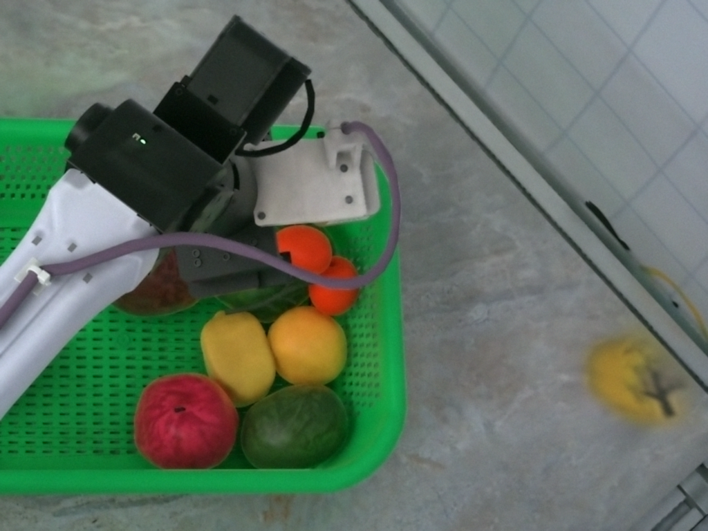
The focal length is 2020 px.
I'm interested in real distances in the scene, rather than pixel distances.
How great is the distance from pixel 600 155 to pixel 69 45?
0.41 meters

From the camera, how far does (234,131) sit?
113.7cm

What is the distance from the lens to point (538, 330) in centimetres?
152.5

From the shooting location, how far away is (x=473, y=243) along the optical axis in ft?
5.05

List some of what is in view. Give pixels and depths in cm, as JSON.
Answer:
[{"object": "red pomegranate", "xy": [200, 417], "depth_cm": 138.0}, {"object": "green avocado", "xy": [295, 442], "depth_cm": 140.3}]

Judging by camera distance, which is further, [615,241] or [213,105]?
[615,241]

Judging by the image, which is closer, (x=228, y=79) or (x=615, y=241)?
(x=228, y=79)

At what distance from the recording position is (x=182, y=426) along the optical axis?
4.514ft

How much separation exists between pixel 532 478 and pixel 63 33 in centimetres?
48.8

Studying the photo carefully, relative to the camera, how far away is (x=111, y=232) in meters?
1.06

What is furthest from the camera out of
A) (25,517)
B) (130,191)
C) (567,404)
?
(567,404)

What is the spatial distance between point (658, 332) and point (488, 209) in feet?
0.53

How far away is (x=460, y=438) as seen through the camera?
58.48 inches

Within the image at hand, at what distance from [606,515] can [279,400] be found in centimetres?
26.3

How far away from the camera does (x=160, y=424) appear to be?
4.531 ft

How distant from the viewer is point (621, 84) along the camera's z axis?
56.69 inches

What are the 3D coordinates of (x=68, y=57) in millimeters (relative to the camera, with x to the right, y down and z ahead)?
(-216, -158, 1534)

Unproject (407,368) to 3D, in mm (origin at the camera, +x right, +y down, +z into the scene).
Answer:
(40, 76, 1496)
